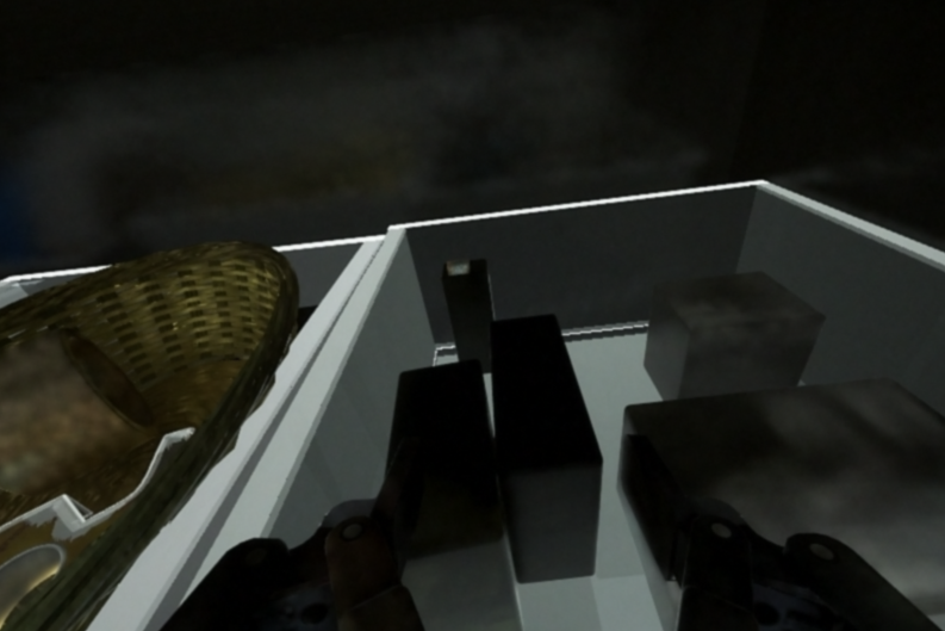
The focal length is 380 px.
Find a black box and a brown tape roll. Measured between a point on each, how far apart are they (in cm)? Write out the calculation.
Black box: pixel (548, 466), depth ≈ 13.9 cm
Brown tape roll: pixel (14, 418), depth ≈ 13.8 cm
Gap across the image ≈ 19.4 cm
Depth gap = 13.9 - 13.8 = 0.1 cm
Total distance = √(gap across the image² + depth gap²) = √(19.4² + 0.1²) = 19.4 cm
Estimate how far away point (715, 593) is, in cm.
7.3
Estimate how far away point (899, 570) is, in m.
0.118
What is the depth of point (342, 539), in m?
0.085
